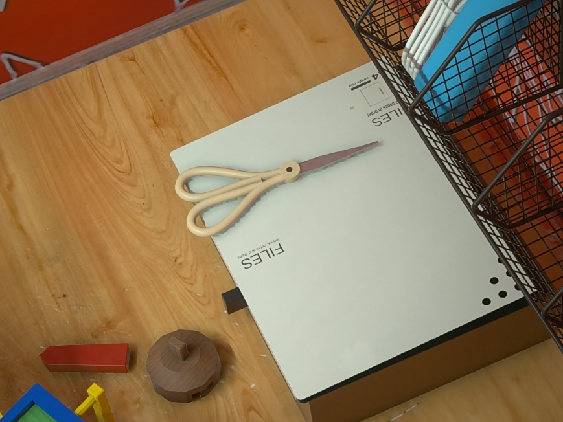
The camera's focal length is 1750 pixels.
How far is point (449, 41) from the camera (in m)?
1.42
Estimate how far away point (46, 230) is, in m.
1.77
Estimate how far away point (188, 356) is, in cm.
162.6
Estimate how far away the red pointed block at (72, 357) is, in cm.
169.2
